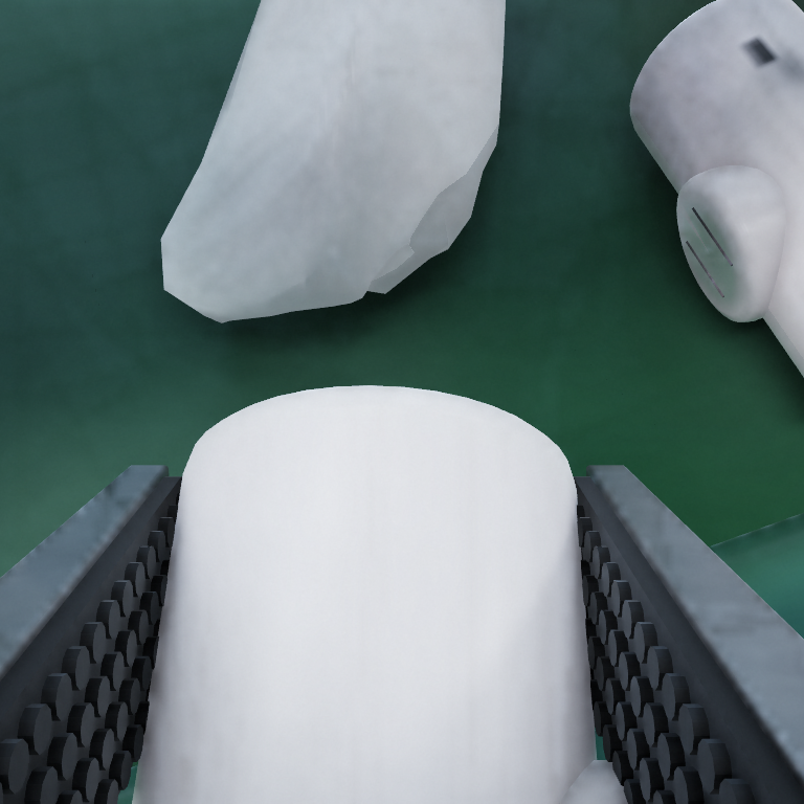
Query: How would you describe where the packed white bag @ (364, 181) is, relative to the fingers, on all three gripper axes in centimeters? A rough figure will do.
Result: left: 0, then up: 4, then forward: 6
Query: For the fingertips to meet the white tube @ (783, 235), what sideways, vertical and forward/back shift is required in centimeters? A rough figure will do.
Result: right: 8, then up: 3, then forward: 9
